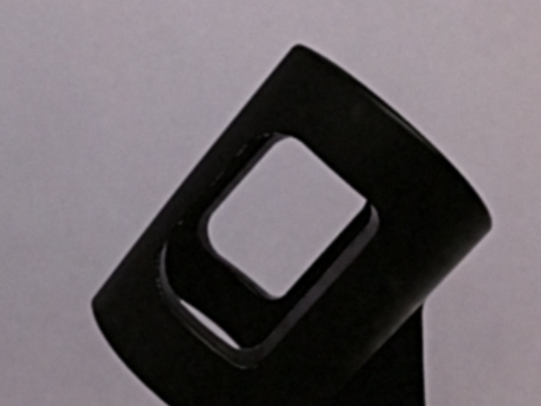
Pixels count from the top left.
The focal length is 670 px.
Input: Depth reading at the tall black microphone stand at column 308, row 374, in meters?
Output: approximately 0.085 m
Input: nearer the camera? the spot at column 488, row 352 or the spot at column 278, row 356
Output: the spot at column 278, row 356
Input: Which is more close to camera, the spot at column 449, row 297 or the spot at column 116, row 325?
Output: the spot at column 116, row 325
